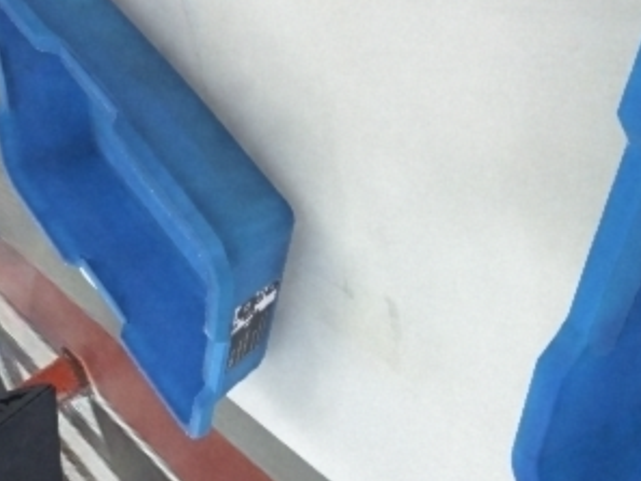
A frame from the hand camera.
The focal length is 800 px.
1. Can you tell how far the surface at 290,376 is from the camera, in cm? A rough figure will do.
62 cm
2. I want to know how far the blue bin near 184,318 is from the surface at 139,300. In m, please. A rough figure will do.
0.04 m
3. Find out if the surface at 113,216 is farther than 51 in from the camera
No
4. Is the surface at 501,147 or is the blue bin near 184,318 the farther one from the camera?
The blue bin near 184,318
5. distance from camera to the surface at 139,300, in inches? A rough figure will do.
26 in
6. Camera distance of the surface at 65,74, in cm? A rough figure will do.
67 cm
